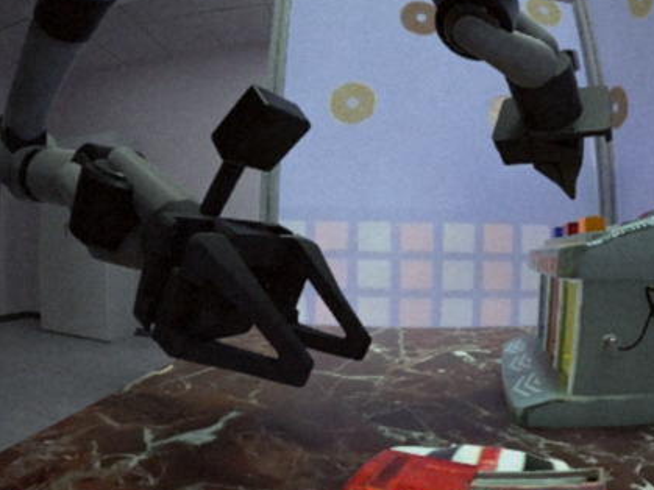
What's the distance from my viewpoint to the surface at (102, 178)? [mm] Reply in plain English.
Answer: The distance between the lens and the surface at (102, 178) is 233 millimeters.
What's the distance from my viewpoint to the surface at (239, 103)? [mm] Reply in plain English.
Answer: The distance between the lens and the surface at (239, 103) is 203 millimeters.
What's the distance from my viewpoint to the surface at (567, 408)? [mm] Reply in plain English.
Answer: The distance between the lens and the surface at (567, 408) is 235 millimeters.
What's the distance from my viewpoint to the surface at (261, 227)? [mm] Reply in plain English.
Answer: The distance between the lens and the surface at (261, 227) is 246 millimeters.
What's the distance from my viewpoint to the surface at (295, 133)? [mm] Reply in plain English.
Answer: The distance between the lens and the surface at (295, 133) is 221 millimeters.
